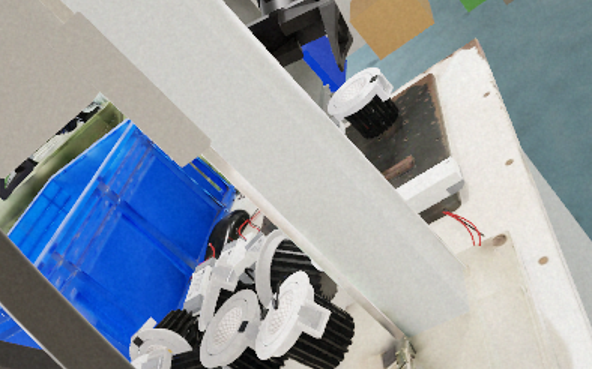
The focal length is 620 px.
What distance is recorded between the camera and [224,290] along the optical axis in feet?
2.220

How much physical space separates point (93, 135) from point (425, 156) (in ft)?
2.462

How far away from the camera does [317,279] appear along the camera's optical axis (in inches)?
24.66

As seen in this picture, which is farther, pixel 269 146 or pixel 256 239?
pixel 256 239

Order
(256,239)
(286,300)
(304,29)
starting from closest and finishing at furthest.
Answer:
1. (286,300)
2. (304,29)
3. (256,239)

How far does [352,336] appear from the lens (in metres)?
0.574

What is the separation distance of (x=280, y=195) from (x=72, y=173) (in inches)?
29.68

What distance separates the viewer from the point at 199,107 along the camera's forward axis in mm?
413

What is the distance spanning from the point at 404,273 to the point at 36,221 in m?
0.783

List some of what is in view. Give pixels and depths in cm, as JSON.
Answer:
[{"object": "grey column", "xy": [217, 59], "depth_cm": 39.1}, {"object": "white driver box", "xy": [445, 185], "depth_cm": 62.7}, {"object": "led light", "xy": [307, 335], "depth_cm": 55.7}]

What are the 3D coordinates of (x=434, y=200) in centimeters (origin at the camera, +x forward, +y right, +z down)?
(63.8, 14.3, 1.6)

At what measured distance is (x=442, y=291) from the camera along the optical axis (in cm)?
49.3

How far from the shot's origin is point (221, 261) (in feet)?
2.273

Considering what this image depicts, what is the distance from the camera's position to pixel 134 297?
827 mm

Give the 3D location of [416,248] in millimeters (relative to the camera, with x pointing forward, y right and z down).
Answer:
(477, 93, 49)

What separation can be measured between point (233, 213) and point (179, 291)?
143 millimetres

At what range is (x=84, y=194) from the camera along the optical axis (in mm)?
815

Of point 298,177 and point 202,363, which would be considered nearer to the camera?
point 298,177
